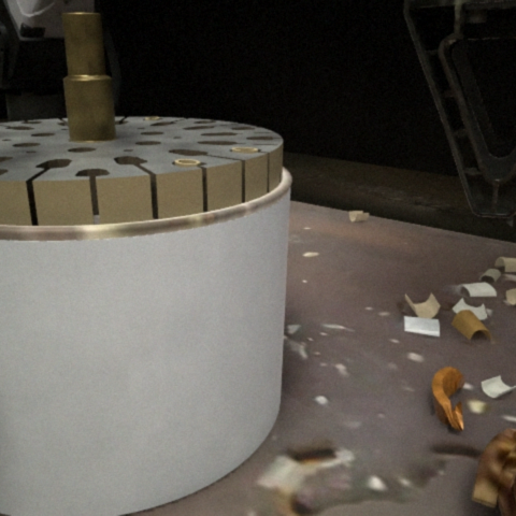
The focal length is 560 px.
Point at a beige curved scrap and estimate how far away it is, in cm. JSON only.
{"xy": [429, 312], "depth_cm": 28.9}
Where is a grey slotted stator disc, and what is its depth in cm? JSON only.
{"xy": [74, 180], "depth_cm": 12.9}
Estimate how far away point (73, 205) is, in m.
0.131
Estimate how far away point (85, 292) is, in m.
0.135
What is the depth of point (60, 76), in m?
0.531
